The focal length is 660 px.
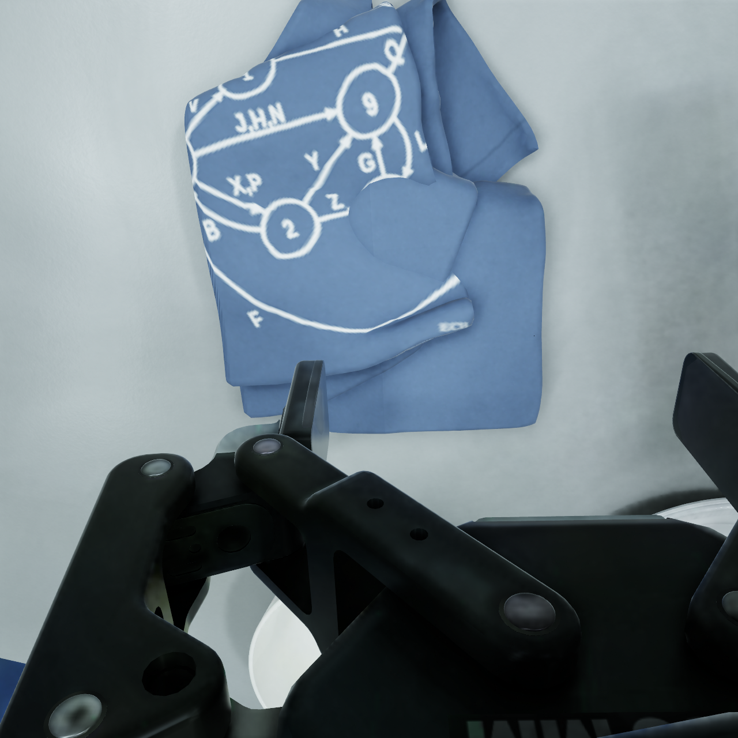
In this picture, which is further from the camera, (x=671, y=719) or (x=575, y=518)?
(x=575, y=518)

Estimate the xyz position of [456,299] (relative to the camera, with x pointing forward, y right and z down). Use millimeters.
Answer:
(341, 45, -36)

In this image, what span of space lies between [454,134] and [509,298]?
89 mm

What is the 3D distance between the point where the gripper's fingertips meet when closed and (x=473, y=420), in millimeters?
208

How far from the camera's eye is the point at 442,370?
14.43 inches

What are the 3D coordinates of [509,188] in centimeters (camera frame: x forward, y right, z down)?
(34.2, 7.2, -9.3)

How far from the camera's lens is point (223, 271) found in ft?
1.075

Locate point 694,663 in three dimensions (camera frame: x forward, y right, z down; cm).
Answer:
(7.7, 3.8, 3.4)

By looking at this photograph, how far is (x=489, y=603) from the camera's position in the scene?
0.256 feet

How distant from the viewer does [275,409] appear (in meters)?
0.392

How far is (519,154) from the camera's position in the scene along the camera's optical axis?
0.341m

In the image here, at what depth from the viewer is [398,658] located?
79 millimetres

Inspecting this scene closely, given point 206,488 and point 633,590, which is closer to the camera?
point 633,590

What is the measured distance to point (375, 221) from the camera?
32.6cm

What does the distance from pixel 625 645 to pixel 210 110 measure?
11.23 inches

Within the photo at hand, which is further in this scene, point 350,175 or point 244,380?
point 244,380

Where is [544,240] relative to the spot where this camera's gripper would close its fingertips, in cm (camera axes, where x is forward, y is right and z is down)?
(15.9, 5.6, -6.5)

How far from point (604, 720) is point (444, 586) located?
0.071 ft

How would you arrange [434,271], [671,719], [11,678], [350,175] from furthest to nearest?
[11,678] → [434,271] → [350,175] → [671,719]

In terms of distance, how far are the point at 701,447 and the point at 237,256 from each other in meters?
0.235

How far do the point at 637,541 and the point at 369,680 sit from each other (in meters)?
0.045

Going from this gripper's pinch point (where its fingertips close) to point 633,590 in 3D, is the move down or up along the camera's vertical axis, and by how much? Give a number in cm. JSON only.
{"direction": "down", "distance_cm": 2.9}

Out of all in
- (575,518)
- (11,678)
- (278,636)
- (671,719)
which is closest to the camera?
(671,719)

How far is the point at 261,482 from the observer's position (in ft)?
0.362

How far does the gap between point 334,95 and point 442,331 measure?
12.2 cm

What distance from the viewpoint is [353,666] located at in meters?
0.078

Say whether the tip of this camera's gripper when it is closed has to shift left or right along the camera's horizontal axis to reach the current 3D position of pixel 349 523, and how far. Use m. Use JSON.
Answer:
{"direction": "left", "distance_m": 0.036}
